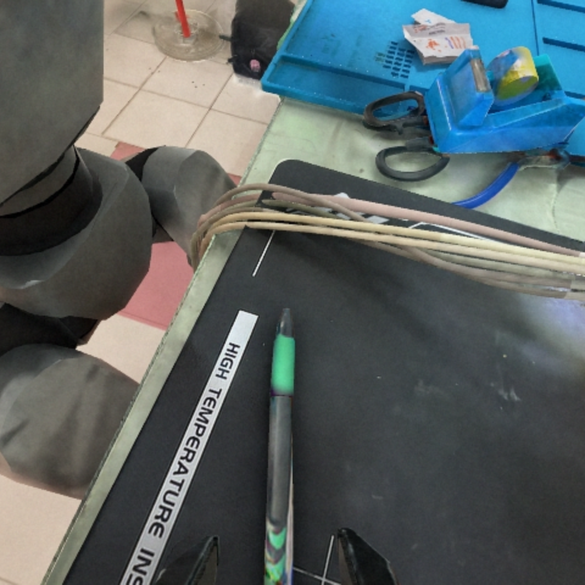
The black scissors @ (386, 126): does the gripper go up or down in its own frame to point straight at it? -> Up.
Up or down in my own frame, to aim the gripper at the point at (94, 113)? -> Up.
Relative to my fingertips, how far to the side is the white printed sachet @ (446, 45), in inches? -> 5.5 in to the right.
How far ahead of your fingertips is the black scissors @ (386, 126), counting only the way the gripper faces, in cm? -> Roughly 19.8 cm.
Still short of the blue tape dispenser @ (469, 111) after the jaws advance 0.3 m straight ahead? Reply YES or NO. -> NO.
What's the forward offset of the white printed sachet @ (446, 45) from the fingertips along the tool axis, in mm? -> Roughly 263 mm.
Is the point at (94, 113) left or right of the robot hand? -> Left.
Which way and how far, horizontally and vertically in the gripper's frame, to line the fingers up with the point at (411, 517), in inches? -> 1.9 in to the right and 1.0 in down.
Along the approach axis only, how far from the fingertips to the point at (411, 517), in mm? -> Roughly 37 mm.
